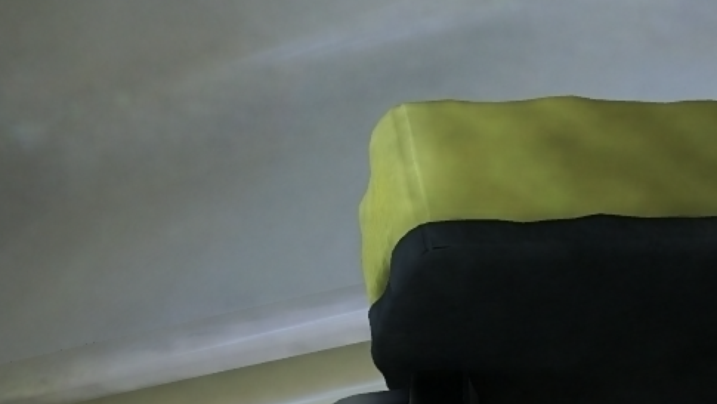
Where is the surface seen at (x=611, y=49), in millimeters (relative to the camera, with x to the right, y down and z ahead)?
(91, -55, 386)

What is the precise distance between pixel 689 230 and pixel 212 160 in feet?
1.174

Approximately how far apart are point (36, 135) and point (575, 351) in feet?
1.356

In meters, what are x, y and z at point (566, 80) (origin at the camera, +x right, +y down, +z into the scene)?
(0.074, -0.043, 0.381)

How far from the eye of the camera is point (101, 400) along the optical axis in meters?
0.362

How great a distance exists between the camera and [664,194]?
0.109 m

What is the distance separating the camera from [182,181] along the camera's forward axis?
448mm

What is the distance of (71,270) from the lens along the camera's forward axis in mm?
422

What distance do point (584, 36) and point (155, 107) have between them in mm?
189

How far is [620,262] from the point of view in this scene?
108 mm

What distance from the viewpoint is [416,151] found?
113 mm

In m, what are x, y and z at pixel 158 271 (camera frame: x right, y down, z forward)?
(-0.070, 0.025, 0.391)

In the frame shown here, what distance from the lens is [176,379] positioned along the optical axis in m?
0.351

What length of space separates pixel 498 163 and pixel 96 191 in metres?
0.385

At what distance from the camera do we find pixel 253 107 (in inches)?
18.09

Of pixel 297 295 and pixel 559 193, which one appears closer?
pixel 559 193

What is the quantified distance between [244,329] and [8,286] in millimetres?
139

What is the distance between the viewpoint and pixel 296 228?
375 millimetres

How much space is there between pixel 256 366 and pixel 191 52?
6.90 inches
